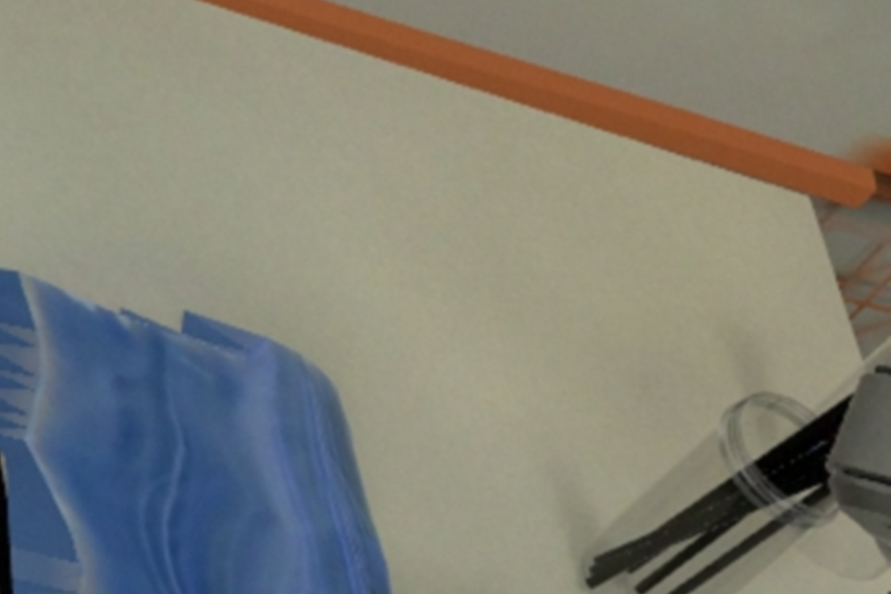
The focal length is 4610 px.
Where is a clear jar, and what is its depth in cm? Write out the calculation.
Position in the image: (716, 532)
Edge pixels: (667, 470), (764, 572)
Span in the image = sqrt((764 - 667)^2 + (572 - 470)^2) = 141 px
Real span: about 9.5 cm
Depth = focal length * real span / span in the image = 4610 * 9.5 / 141 = 310.6 cm
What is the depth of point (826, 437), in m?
3.113
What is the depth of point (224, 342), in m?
3.090
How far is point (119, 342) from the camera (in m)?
3.025
